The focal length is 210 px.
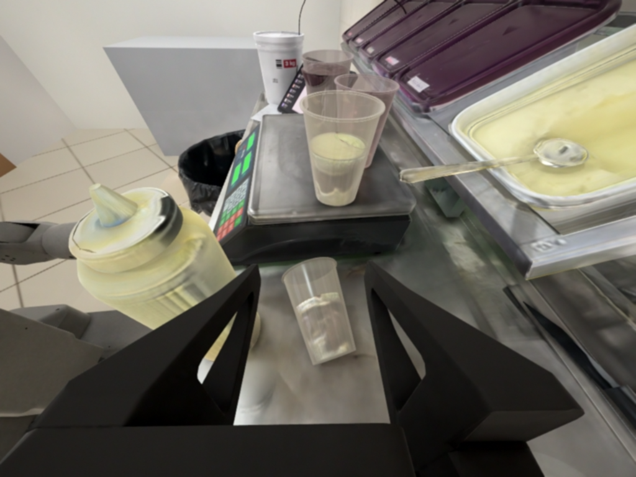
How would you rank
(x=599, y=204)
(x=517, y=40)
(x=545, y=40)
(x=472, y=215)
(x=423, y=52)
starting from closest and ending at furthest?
(x=599, y=204)
(x=545, y=40)
(x=517, y=40)
(x=423, y=52)
(x=472, y=215)

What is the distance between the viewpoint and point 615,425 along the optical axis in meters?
0.216

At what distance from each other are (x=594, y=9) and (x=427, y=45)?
17.3 centimetres

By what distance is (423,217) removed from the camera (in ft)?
1.385

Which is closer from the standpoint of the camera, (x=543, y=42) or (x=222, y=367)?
(x=222, y=367)

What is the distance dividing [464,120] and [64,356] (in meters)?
1.043

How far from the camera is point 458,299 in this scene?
0.307 meters

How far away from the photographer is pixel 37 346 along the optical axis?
53.2 centimetres

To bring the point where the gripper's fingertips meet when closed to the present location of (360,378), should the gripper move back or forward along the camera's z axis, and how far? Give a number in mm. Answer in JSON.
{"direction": "forward", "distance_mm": 125}

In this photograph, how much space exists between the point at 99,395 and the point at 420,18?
0.640 m

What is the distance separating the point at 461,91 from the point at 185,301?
31.9 centimetres

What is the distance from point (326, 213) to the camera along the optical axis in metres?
0.261

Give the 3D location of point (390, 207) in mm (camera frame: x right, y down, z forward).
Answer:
(94, -40, 267)

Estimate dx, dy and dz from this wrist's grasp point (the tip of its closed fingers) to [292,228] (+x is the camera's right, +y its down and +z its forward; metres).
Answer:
(-0.030, -0.032, 0.158)

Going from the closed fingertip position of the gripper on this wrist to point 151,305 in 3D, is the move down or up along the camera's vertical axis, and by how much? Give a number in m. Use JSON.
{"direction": "down", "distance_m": 0.022}

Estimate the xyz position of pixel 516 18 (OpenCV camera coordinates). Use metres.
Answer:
(0.230, -0.254, 0.241)

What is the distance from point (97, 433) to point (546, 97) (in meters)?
0.320

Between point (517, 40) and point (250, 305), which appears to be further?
point (517, 40)

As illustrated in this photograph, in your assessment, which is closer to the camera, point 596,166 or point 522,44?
point 596,166

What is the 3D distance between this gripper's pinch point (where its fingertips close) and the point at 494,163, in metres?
0.144

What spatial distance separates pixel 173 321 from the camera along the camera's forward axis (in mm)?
64

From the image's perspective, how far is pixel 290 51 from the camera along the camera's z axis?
0.701 m

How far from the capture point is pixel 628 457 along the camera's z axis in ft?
0.667

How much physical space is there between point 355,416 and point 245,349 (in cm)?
19.9

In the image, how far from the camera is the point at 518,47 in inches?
8.33

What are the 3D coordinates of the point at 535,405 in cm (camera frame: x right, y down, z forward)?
(4.0, 3.1, 3.8)

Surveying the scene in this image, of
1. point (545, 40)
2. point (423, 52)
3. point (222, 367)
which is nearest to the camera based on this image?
point (222, 367)
